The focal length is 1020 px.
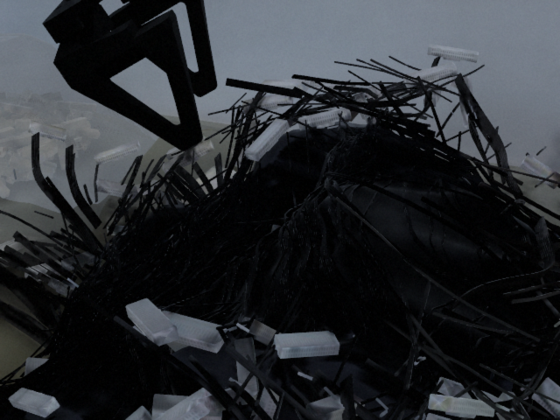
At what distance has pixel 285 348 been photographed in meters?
0.320

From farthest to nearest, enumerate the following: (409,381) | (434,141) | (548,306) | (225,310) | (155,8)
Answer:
(155,8)
(434,141)
(548,306)
(225,310)
(409,381)

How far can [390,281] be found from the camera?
0.372m

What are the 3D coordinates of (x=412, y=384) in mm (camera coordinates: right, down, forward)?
(43, 57, 335)

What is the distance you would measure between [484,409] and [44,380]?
0.189 m

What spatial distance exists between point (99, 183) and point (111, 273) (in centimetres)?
11.6

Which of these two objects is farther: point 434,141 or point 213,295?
point 434,141

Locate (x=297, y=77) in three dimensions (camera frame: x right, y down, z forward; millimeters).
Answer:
(8, -61, 467)

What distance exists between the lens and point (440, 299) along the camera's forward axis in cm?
37.4

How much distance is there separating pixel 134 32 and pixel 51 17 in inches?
1.94

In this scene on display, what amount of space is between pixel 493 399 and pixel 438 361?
2.4 cm

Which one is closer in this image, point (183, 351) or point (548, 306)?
point (183, 351)

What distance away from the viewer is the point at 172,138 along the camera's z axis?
1.900 feet

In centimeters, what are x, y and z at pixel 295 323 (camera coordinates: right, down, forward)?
(0.5, 4.0, 35.8)

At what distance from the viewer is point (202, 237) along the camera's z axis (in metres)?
0.499

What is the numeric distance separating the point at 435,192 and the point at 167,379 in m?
0.185

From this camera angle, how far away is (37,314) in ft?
1.805

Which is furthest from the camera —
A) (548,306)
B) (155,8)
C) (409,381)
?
(155,8)

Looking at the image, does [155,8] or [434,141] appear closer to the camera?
[434,141]

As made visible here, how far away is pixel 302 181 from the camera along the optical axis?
0.539 metres

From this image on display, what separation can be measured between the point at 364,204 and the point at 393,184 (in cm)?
5.2

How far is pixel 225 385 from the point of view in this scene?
33.8cm

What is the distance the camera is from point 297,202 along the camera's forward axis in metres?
0.539
